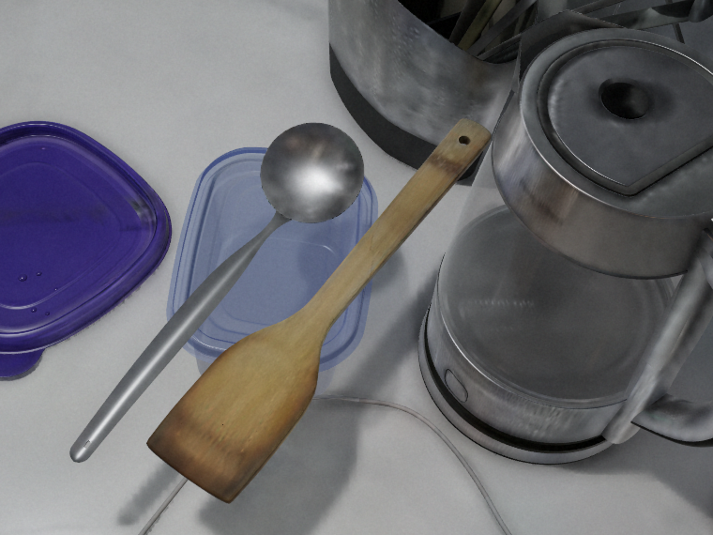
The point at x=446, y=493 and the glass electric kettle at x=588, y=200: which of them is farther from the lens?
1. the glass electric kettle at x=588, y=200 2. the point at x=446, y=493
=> 2
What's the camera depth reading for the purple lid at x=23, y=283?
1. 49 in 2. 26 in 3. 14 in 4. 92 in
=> 2
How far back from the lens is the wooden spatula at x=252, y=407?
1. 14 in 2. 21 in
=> 2
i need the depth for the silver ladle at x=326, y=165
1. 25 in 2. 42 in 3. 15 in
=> 1
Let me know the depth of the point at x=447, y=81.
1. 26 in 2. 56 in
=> 1
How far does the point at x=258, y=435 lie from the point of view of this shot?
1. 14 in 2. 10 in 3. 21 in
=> 3
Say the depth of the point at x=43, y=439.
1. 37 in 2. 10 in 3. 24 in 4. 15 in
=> 3
